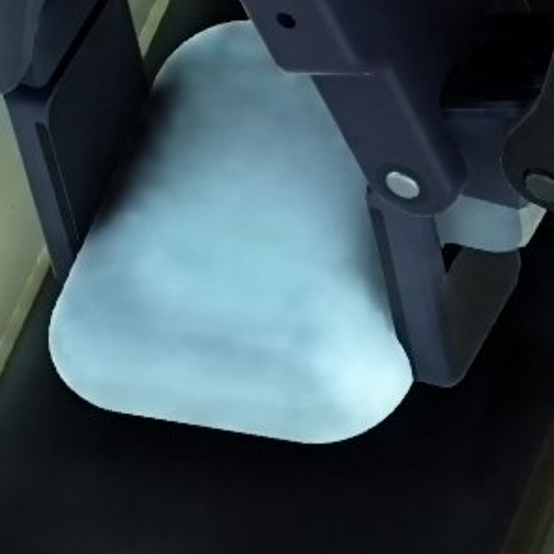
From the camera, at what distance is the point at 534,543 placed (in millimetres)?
583

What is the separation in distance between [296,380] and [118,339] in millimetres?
24

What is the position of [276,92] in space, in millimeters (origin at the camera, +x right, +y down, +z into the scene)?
(0, -23, 579)

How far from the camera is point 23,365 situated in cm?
60.7

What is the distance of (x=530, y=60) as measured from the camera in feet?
1.747

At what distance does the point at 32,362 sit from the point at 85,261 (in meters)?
0.031

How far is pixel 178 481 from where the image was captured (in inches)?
23.40

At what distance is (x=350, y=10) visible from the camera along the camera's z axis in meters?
0.517

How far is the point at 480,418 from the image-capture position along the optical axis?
58.9 centimetres

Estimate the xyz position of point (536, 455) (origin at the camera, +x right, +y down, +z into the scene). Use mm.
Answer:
(32, 22, 585)

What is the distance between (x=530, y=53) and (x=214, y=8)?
0.099 m

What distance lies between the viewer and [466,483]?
58.5cm

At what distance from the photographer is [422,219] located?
1.800 feet

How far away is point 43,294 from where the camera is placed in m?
0.611

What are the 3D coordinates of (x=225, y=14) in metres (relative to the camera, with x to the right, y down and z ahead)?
(-0.007, -0.035, 0.623)
